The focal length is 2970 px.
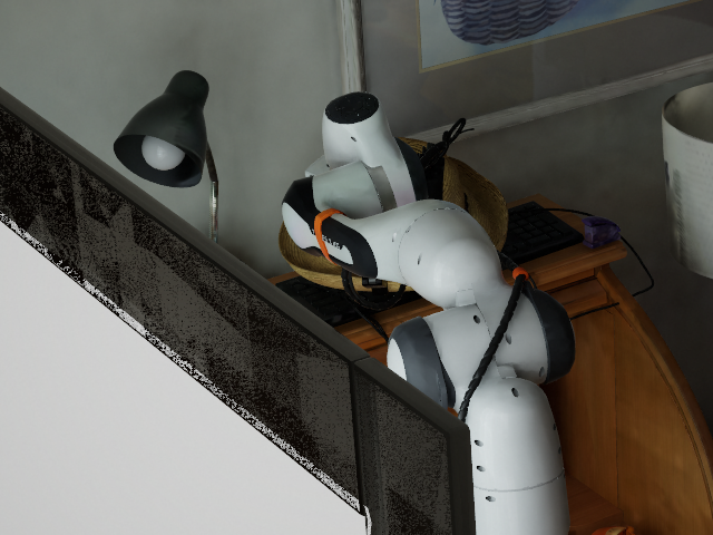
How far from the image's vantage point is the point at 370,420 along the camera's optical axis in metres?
2.03

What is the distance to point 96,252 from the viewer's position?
2.46 metres

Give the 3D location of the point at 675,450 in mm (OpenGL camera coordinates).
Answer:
(452, -259, -4200)

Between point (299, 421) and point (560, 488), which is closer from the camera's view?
point (299, 421)

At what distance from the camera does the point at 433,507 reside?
201.8 cm

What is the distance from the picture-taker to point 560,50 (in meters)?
4.40

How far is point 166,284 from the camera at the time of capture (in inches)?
92.14

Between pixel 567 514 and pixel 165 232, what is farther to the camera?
pixel 567 514

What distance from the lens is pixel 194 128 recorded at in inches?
150.01

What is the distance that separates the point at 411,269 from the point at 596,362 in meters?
0.94

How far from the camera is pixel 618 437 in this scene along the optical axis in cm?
433.2

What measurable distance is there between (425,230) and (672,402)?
84.3 cm

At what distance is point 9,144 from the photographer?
252.2 cm

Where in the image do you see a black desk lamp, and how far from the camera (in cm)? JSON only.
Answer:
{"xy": [178, 126], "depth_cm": 379.6}

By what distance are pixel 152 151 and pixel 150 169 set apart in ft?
0.26

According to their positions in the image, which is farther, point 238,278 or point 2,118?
point 2,118

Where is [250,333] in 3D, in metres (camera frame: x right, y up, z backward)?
(-0.078, -0.049, -2.172)

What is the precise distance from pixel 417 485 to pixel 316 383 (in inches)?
5.54
